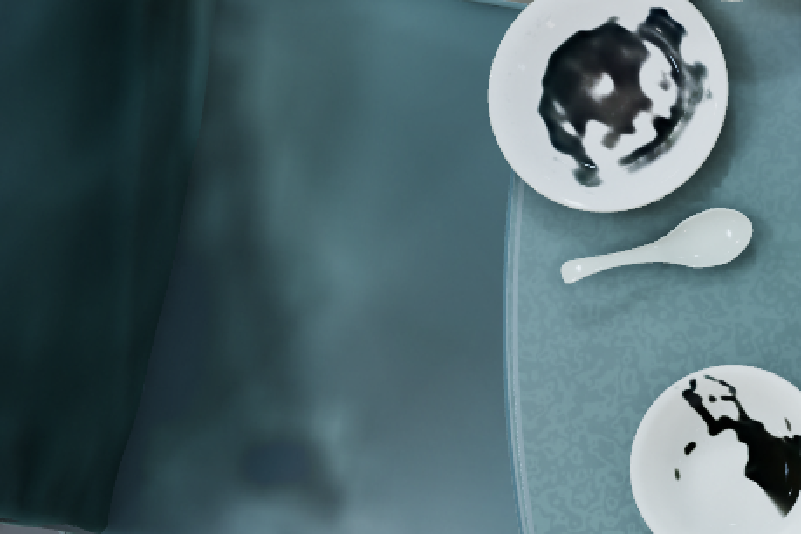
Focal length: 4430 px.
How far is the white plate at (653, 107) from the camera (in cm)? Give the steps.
Actual span ≈ 14.2 cm
Opposite edges: (488, 106), (727, 106)
Apparent span = 727 - 488 = 239 px
Depth = focal length × actual span / apparent span = 4430 × 14.2 / 239 = 263.2 cm
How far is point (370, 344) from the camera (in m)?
2.956
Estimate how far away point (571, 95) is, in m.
2.628
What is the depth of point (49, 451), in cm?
287.9
